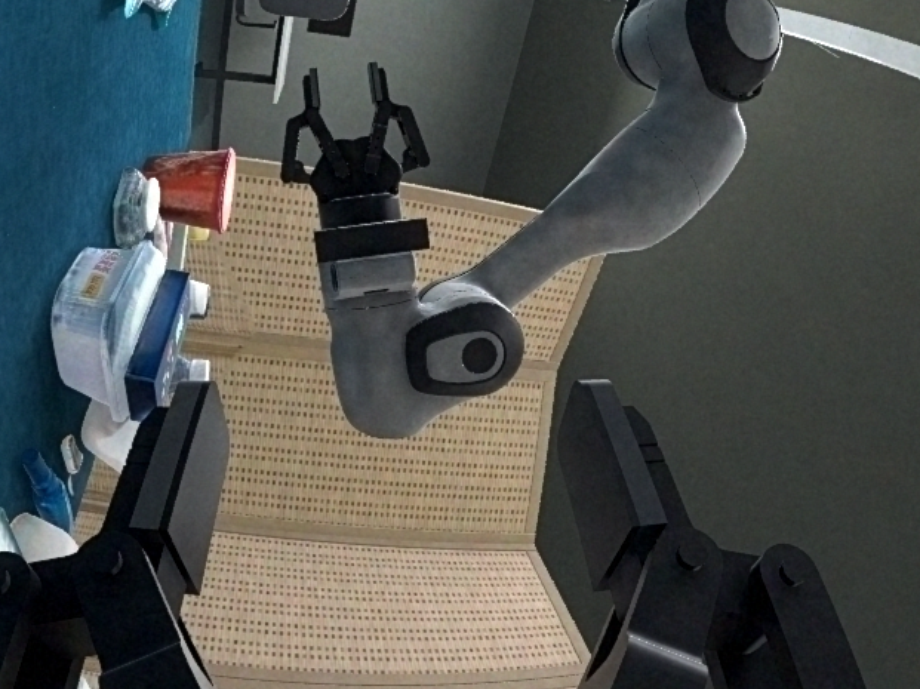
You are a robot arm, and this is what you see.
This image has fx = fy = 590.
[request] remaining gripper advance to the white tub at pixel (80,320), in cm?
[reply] The forward distance from the fingertips along the gripper's pointing direction to the white tub at pixel (80,320) is 29.8cm.
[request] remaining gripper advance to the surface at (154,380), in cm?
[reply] The forward distance from the fingertips along the gripper's pointing direction to the surface at (154,380) is 28.0cm.
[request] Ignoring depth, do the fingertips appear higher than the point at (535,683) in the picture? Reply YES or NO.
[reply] YES.
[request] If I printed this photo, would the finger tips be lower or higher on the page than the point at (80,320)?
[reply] In the photo, the finger tips appear lower than the point at (80,320).
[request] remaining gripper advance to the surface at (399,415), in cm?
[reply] The forward distance from the fingertips along the gripper's pointing direction to the surface at (399,415) is 28.8cm.
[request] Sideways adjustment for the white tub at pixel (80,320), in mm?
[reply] To be in line with the white tub at pixel (80,320), the fingertips should slide 263mm left.
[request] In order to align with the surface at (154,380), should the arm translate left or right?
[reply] The side of the gripper that the surface at (154,380) is on is the left.
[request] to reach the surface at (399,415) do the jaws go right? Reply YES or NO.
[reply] YES
